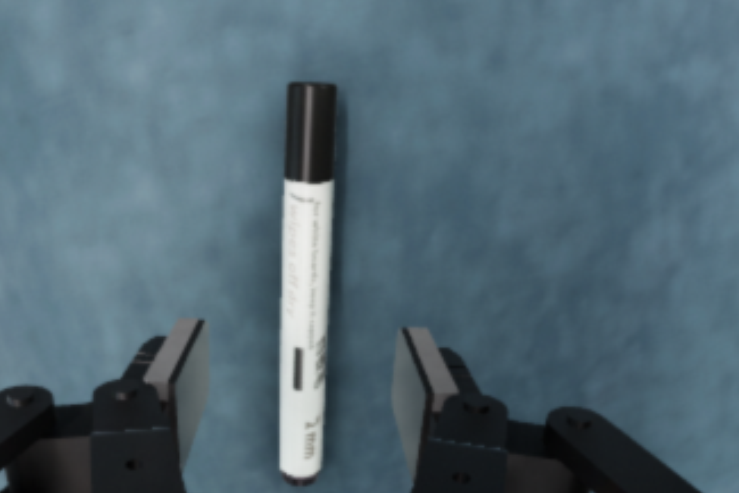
What is the two-direction offset between the gripper axis and the spot at (683,387)?
a) left: 6.3 in, down: 2.0 in
b) right: 6.3 in, up: 2.0 in
c) left: 6.3 in, up: 2.0 in
d) right: 6.3 in, down: 2.0 in
d)
What is the depth gap between the gripper fingertips and the spot at (683,387), along the approach direction only?
a) 1.7 in
b) 2.8 in
b)
